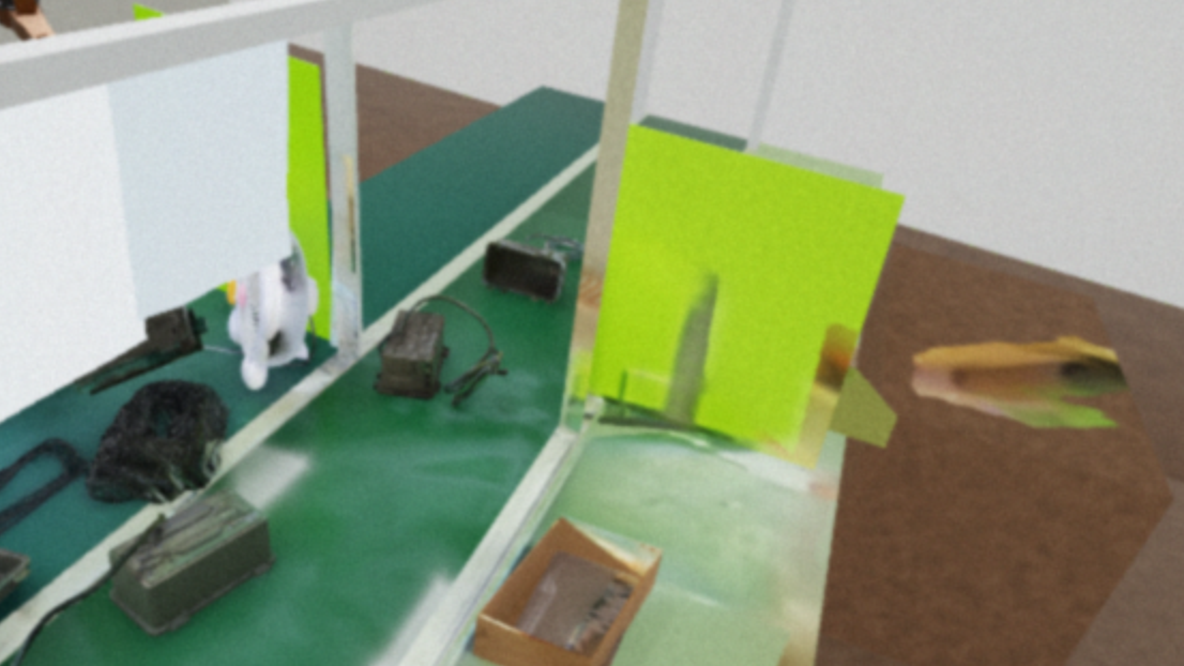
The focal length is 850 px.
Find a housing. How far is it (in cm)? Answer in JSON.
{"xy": [215, 564], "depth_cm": 105.8}
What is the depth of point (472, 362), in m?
1.623
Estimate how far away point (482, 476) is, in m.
1.359
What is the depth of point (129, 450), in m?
1.189
